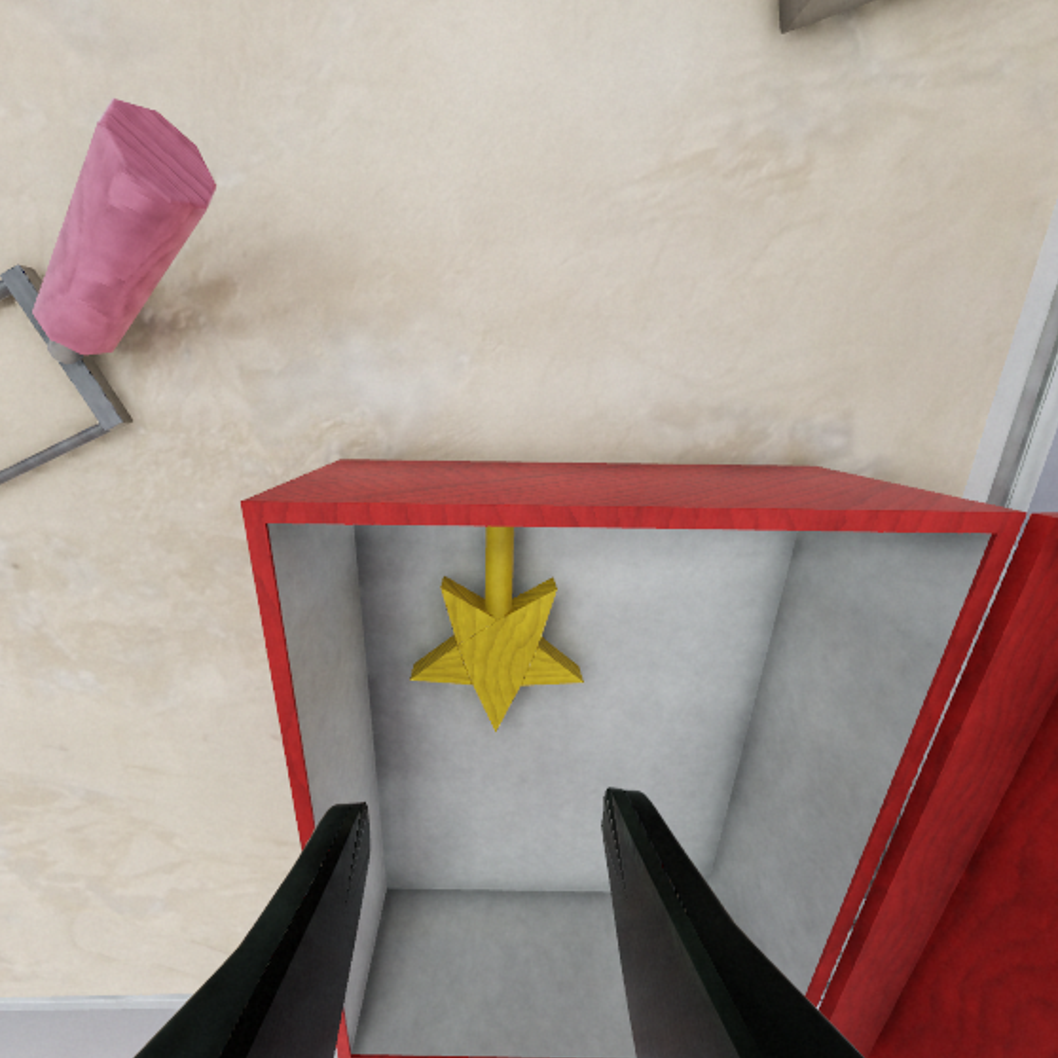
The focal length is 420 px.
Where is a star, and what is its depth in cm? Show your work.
Pixel: (510, 643)
Edge pixels: (440, 586), (556, 684)
Size in pixels = sqrt((556 - 440)^2 + (684 - 586)^2) = 152 px
True size: about 6.0 cm
Distance from the camera = focal length * true size / size in pixels = 420 * 6.0 / 152 = 16.6 cm
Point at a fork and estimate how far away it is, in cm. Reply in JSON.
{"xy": [167, 181], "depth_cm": 8.2}
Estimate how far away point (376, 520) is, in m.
0.09
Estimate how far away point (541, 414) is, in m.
0.15
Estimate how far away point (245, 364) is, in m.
0.14
